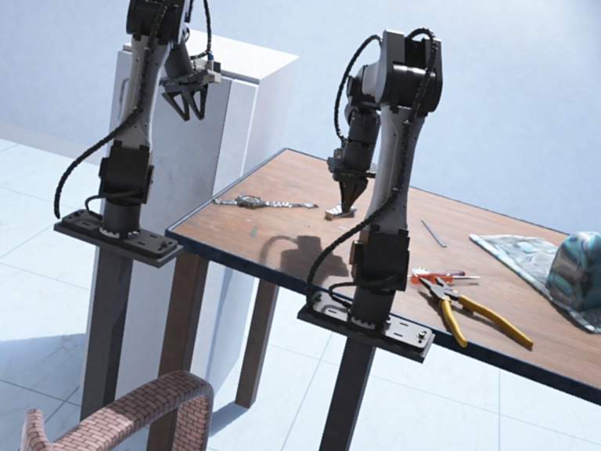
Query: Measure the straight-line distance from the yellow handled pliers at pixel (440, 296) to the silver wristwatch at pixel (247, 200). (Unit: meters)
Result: 0.49
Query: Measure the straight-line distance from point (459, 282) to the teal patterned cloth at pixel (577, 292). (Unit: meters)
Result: 0.22
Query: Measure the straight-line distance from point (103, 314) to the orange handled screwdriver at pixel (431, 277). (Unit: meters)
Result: 0.61
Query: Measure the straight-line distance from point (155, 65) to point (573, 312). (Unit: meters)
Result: 0.89
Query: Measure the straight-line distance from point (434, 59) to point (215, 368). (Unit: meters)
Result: 1.32
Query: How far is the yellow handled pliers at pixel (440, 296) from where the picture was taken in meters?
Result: 1.43
